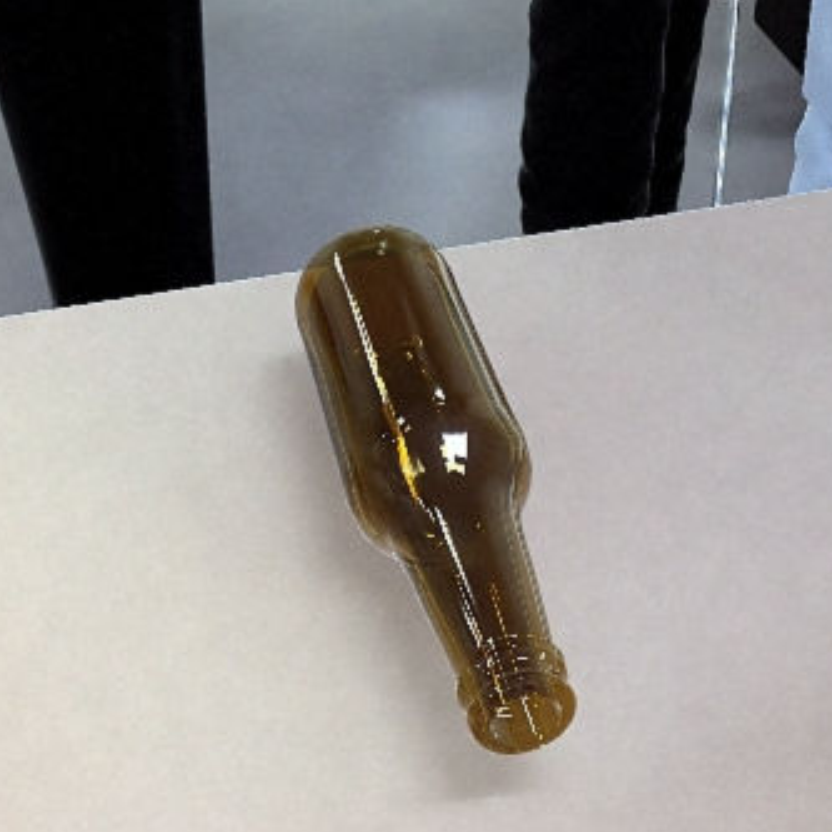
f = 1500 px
Prompt: Not the length, the width: how wide is the brown bottle?
Response: About 0.051m

Prompt: Compute the depth of the brown bottle in camera coordinates.
Response: About 0.415m

